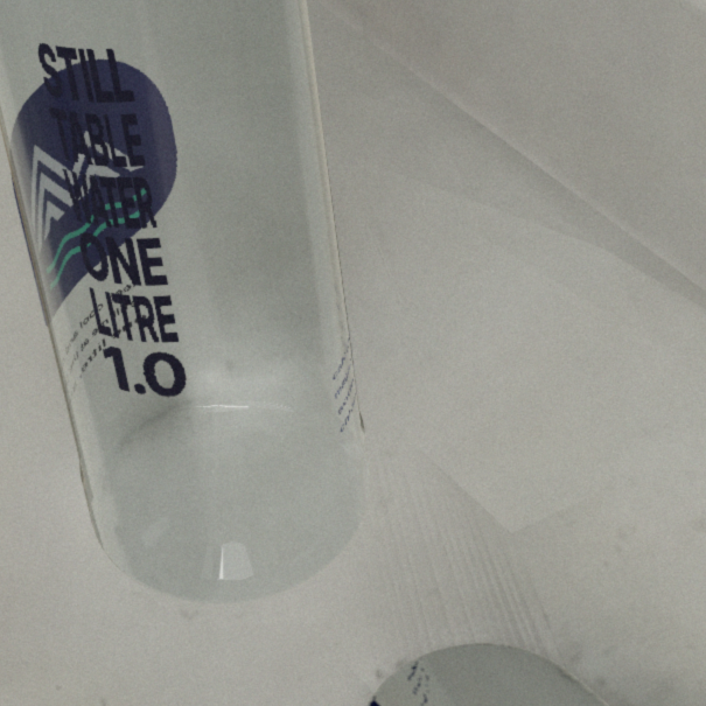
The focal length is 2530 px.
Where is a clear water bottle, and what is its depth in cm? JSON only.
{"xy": [256, 482], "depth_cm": 59.9}
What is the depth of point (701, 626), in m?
0.606
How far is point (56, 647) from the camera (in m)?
0.629
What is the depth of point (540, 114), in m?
0.724
